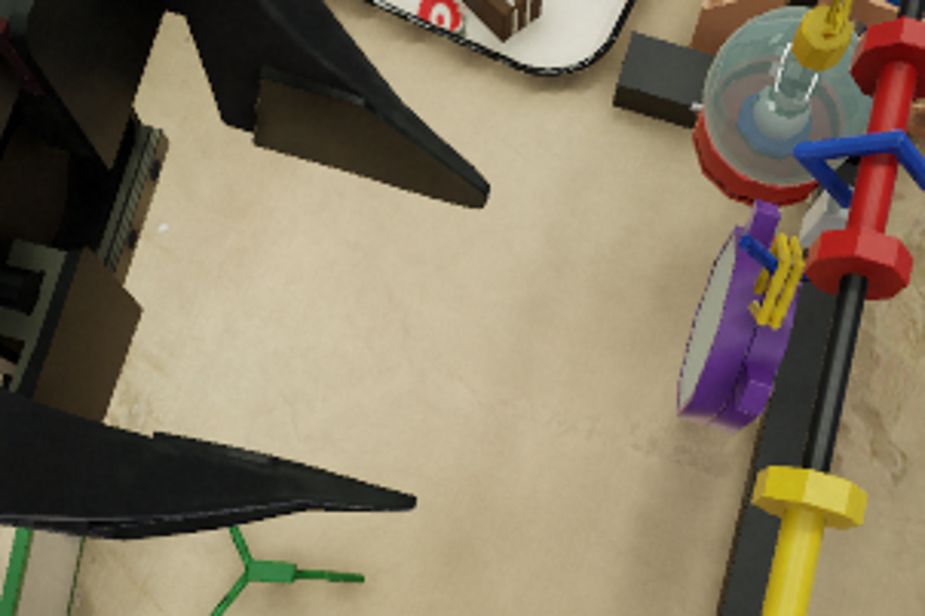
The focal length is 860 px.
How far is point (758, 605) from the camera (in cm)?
48.3
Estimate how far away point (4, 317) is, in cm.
18.0
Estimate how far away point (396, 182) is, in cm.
25.1
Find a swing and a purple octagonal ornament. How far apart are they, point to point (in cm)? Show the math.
Swing: at (35, 577), depth ≈ 41.1 cm
Purple octagonal ornament: at (724, 326), depth ≈ 32.7 cm
Gap across the image ≈ 33.3 cm
Depth gap = 41.1 − 32.7 = 8.4 cm
Total distance = √(gap across the image² + depth gap²) = √(33.3² + 8.4²) = 34.3 cm
